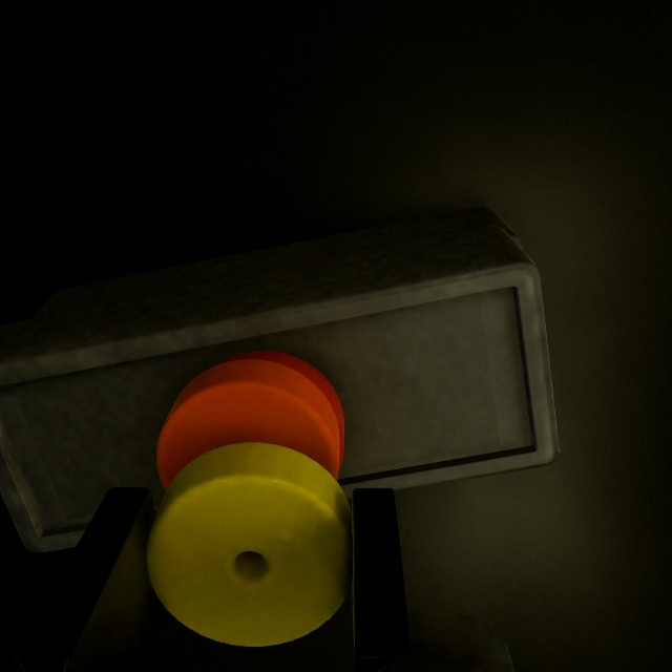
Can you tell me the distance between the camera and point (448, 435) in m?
0.153

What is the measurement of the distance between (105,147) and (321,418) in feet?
0.352

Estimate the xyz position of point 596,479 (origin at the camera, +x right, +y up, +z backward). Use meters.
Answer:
(0.084, -0.046, -0.223)

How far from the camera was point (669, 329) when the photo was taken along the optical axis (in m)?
0.205

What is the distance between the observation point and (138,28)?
176 millimetres

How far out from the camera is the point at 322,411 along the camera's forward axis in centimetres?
12.8

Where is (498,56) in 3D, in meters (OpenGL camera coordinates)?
(0.042, 0.072, -0.178)

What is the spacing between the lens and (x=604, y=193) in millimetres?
190

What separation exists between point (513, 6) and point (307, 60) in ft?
0.175

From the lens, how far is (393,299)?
0.140 meters

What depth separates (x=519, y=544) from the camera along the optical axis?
23.2cm

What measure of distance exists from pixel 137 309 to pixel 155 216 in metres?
0.044

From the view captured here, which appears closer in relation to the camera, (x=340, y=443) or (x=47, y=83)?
(x=340, y=443)

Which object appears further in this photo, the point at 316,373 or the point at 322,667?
the point at 322,667

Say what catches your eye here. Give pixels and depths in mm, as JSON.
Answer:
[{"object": "yellow disc", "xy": [263, 566], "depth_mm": 115}]

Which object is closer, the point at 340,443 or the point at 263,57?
the point at 340,443

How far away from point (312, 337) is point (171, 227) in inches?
2.78

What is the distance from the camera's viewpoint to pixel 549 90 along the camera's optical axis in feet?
0.594
